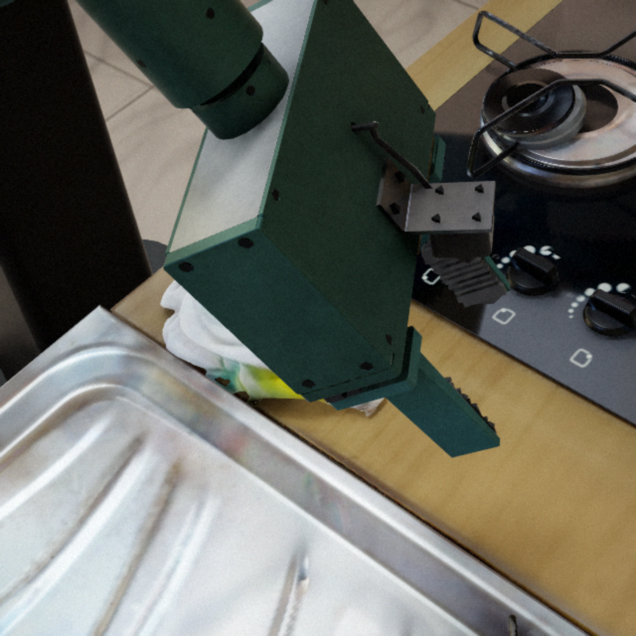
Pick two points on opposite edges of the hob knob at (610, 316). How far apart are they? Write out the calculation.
True size ≈ 2.6 cm
Edges: (603, 335), (618, 296)
Size in the image = √((618 − 603)² + (335 − 296)²) = 42 px
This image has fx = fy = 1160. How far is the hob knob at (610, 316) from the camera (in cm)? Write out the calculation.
Distance from the camera = focal length × true size / size in the image = 1160 × 2.6 / 42 = 71.8 cm
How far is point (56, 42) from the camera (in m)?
0.909
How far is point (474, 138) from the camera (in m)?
0.777
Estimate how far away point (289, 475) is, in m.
0.670
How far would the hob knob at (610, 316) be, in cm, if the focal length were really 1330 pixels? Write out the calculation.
Distance from the camera = focal length × true size / size in the image = 1330 × 2.6 / 42 = 82.3 cm
